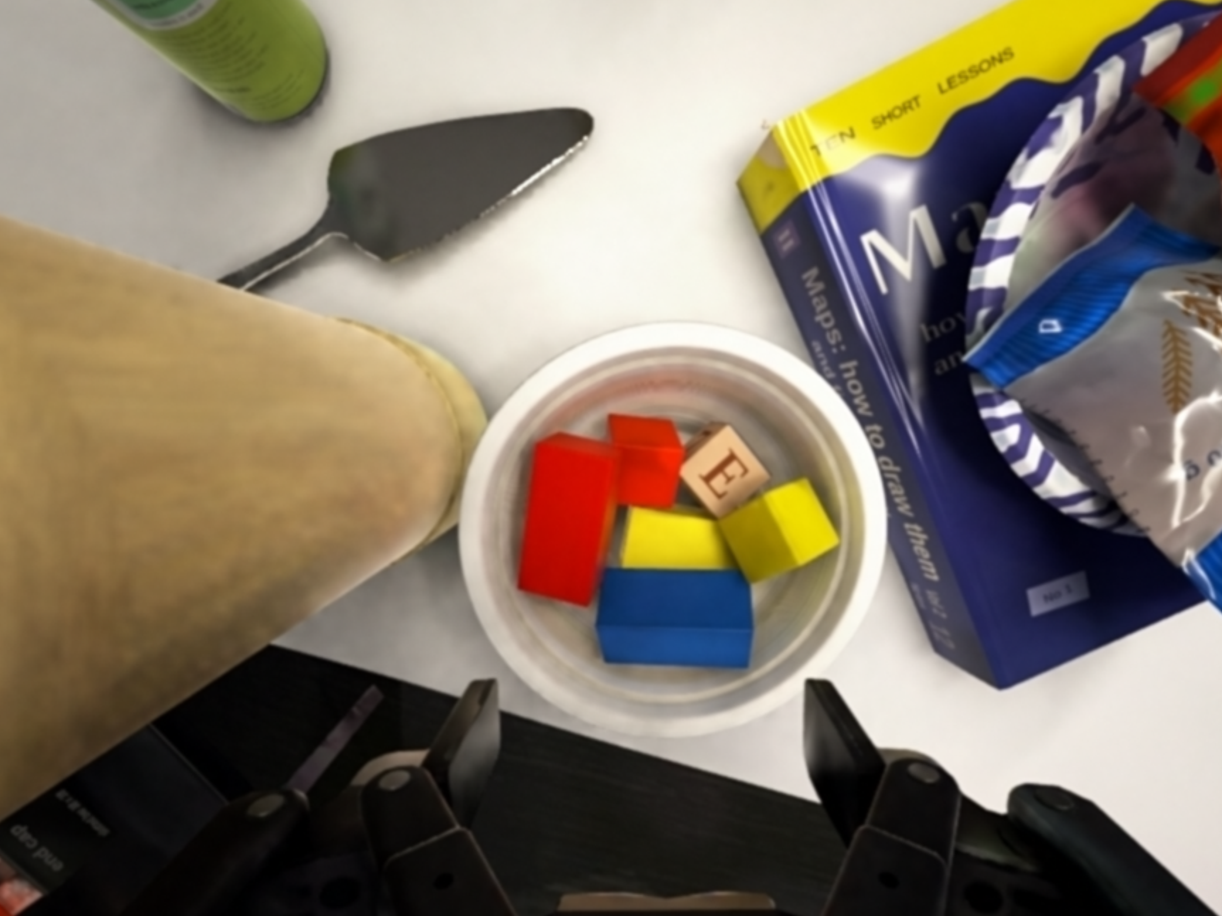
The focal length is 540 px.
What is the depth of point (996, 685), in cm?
23.3
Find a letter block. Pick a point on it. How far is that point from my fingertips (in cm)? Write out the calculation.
Where the fingertips would meet: pixel (652, 695), depth ≈ 15.1 cm
Letter block: pixel (712, 480), depth ≈ 21.7 cm
Ahead = object depth - fingertip depth = 21.7 - 15.1 = 6.6 cm
Right of the fingertips ≈ 2.6 cm
Down from the fingertips ≈ -6.3 cm
Total distance = sqrt(ahead^2 + right^2 + down^2) = sqrt(6.6^2 + 2.6^2 + (-6.3)^2) = 9.5 cm
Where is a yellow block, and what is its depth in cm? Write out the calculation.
Location: (771, 542)
Edges: (733, 553), (822, 509)
Apparent span = sqrt((822 - 733)^2 + (553 - 509)^2) = 99 px
True span ≈ 3.8 cm
Depth = focal length * true span / apparent span = 540 * 3.8 / 99 = 20.7 cm
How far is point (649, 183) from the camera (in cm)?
23.1
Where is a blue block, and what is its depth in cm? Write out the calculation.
Location: (632, 623)
Edges: (596, 616), (753, 619)
Apparent span = sqrt((753 - 596)^2 + (619 - 616)^2) = 157 px
True span ≈ 5.9 cm
Depth = focal length * true span / apparent span = 540 * 5.9 / 157 = 20.3 cm
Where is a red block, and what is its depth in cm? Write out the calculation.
Location: (564, 490)
Edges: (559, 600), (581, 436)
Apparent span = sqrt((581 - 559)^2 + (600 - 436)^2) = 165 px
True span ≈ 6.3 cm
Depth = focal length * true span / apparent span = 540 * 6.3 / 165 = 20.6 cm
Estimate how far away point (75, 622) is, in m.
0.062
